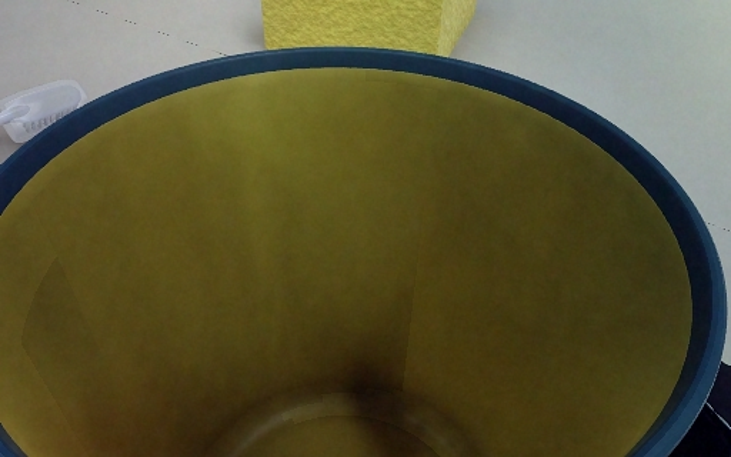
- Need the closer of the spot at pixel (683,16) and the toothbrush at (16,112) to the camera.
- The toothbrush at (16,112).
- The spot at pixel (664,76) and the spot at pixel (320,176): which of them is farther from the lens?
- The spot at pixel (664,76).
- Let me know the depth of the spot at pixel (90,52). Spell it out.
- Three hundred twenty-six millimetres.
- I'd like the distance from the camera to the spot at pixel (568,147). Spell it out.
- Eighty-seven millimetres.
- Range to the spot at pixel (251,130)? Spell it out.
- One hundred two millimetres.
- how far is the spot at pixel (251,130) from the toothbrush at (16,112) in real life
Spell it out.
- One hundred eighty-seven millimetres.
